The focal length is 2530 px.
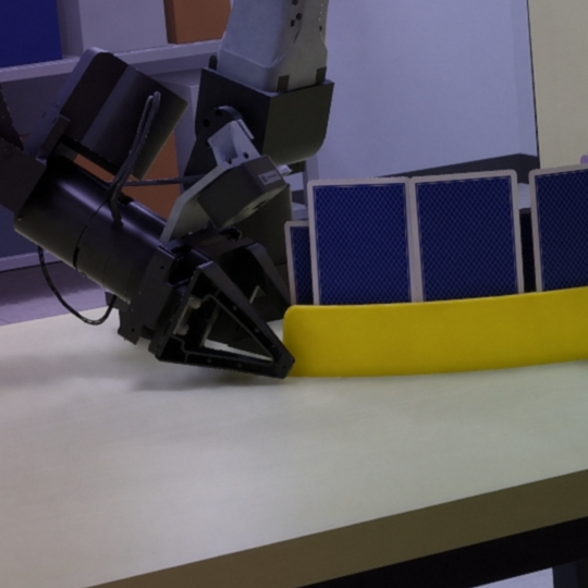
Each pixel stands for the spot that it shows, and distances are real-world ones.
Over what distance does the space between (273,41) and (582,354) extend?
0.992 ft

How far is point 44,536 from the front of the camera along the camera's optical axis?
1263 mm

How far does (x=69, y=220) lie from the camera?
1573 millimetres

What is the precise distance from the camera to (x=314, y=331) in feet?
5.05

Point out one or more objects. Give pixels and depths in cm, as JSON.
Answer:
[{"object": "yellow card rack", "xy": [543, 334], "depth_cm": 152.4}]

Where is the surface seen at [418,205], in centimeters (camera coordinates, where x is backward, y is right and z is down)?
(-151.2, 7.4, -5.3)

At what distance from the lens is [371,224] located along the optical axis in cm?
152.4

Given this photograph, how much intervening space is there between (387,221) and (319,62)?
0.21m

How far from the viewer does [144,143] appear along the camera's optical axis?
62.29 inches

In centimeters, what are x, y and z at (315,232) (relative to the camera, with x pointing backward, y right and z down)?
(-153.4, 1.3, -3.7)

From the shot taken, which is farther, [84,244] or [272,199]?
[272,199]

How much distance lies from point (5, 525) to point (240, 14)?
50.1 cm

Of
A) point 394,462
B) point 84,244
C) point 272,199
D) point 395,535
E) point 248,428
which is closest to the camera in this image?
point 395,535

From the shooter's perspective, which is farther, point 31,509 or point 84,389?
point 84,389

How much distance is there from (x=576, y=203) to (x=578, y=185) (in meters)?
0.01

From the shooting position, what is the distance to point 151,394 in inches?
60.68

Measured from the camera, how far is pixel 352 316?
5.022ft

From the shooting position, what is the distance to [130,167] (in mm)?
1545
